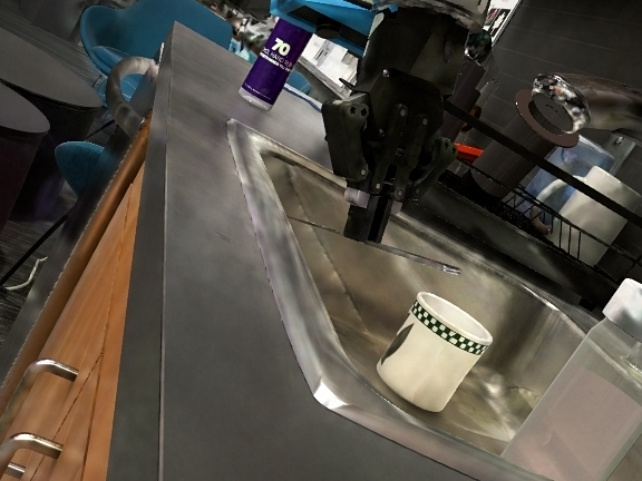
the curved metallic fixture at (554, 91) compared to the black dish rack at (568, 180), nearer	the curved metallic fixture
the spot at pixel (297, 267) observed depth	17.4 in
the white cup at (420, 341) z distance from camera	29.7 in
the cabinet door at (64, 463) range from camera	20.3 in
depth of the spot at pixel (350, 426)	12.1 in
